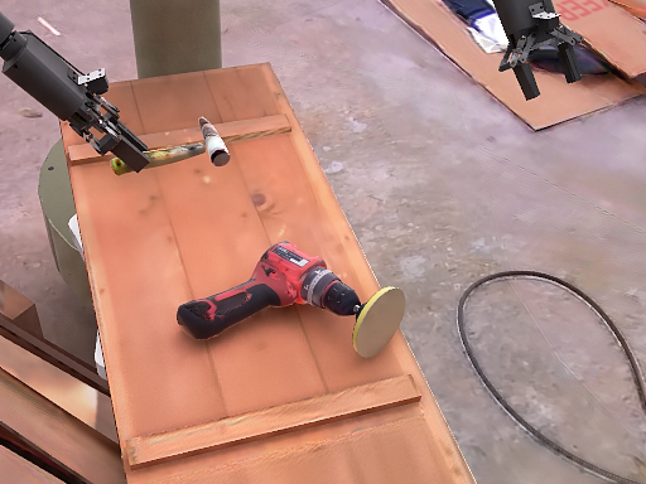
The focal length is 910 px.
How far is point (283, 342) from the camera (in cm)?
115.8
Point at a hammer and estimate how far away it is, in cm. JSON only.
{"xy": [172, 156], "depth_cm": 122.7}
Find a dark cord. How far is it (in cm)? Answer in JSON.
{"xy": [567, 453], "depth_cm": 189.9}
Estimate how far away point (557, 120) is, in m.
2.74
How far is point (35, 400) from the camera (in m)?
1.13
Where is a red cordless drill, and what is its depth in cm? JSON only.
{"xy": [213, 314], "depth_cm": 112.5}
